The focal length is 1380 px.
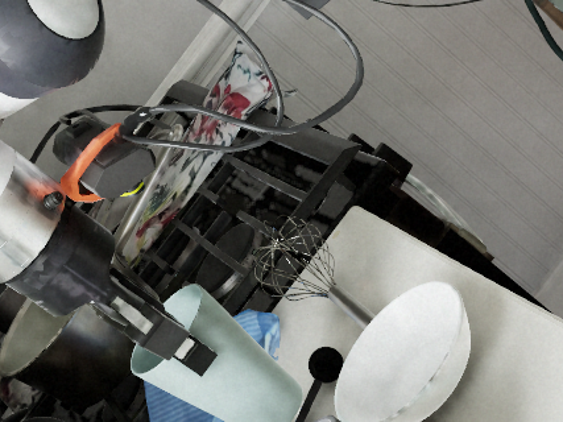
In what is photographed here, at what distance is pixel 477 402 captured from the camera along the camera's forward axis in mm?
1027

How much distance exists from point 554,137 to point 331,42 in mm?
456

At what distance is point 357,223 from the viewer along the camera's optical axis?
1387 mm

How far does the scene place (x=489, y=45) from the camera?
7.781 feet

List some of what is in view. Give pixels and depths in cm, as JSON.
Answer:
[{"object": "steel whisk", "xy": [354, 313], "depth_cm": 122.0}, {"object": "black measuring scoop", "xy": [319, 360], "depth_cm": 124.3}, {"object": "black stove grate", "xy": [334, 156], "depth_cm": 145.1}, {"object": "white bowl", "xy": [398, 376], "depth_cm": 112.8}]

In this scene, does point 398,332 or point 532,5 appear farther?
point 532,5

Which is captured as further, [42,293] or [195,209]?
[195,209]

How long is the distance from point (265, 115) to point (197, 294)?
2.037ft

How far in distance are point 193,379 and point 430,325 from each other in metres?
0.201

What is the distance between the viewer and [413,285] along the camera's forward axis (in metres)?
1.217

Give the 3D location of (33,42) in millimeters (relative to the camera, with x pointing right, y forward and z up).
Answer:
(-162, 899, 110)

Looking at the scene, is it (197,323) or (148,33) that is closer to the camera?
(197,323)

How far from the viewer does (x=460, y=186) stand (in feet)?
7.894

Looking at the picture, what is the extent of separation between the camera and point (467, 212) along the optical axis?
95.25 inches

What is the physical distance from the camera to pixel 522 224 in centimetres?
245.6

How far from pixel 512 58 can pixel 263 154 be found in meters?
0.795

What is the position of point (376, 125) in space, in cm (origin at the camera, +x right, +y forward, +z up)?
(16.1, 233.8, 14.4)

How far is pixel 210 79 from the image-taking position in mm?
2232
